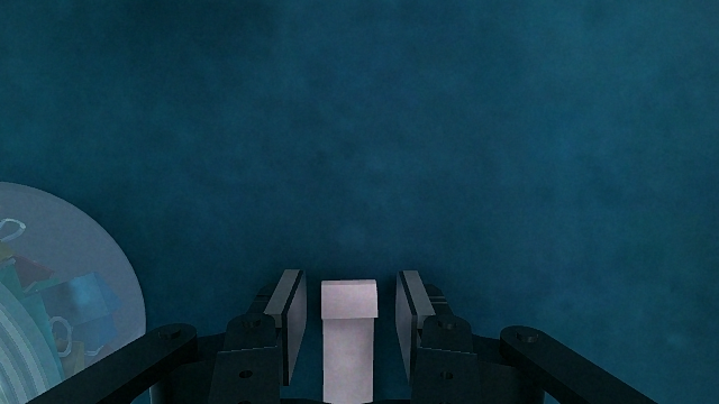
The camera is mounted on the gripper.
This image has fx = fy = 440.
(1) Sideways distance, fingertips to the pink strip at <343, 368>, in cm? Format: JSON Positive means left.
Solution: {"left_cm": 0.3}
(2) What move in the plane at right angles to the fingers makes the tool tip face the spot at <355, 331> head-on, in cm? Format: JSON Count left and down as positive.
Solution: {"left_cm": -0.1, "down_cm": 1.6}
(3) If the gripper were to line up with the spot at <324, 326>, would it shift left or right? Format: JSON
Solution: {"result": "left"}
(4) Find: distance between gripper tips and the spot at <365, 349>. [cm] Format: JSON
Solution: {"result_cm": 2.5}
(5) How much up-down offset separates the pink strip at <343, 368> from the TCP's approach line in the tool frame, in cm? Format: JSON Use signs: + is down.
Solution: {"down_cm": 3.1}
